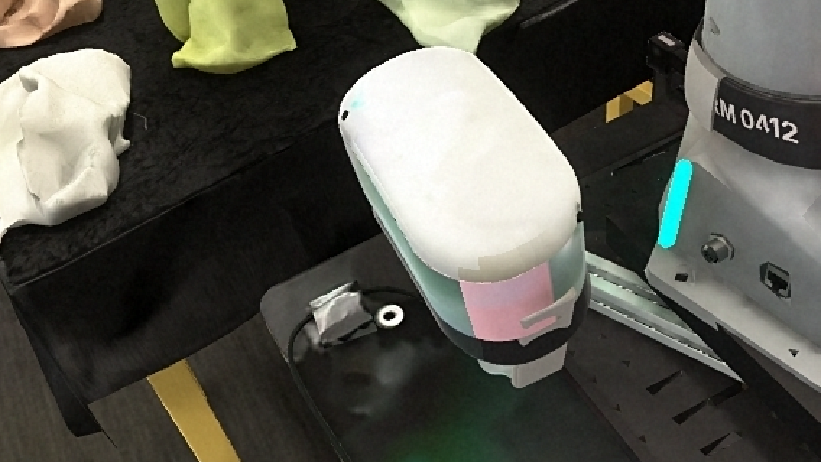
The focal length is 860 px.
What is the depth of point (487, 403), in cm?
57.2
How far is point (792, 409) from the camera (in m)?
0.467
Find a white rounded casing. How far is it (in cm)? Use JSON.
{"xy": [456, 160], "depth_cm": 41.4}
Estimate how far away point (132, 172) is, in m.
0.751
